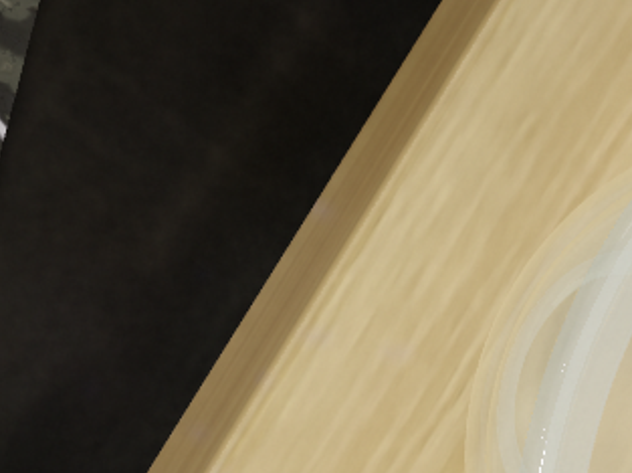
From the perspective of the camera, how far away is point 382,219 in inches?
8.89

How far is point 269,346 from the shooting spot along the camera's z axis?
0.223 metres

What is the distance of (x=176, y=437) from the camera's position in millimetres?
233

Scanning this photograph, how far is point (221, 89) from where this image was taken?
96.0 cm

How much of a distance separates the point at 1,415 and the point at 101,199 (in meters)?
0.218

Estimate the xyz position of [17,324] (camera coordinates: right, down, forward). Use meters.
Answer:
(-0.269, 0.081, 0.892)

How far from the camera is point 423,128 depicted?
22.9 cm

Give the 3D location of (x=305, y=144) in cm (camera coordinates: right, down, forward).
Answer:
(-0.9, -9.1, 100.7)

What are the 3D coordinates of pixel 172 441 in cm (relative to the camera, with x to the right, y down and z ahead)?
(-3.5, 5.0, 23.3)

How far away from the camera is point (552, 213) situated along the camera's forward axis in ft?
0.816

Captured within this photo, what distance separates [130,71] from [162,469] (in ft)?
2.399

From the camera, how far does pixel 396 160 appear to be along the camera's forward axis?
0.228m

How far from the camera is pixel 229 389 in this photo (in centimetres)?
22.7

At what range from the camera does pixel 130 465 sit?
3.125 feet
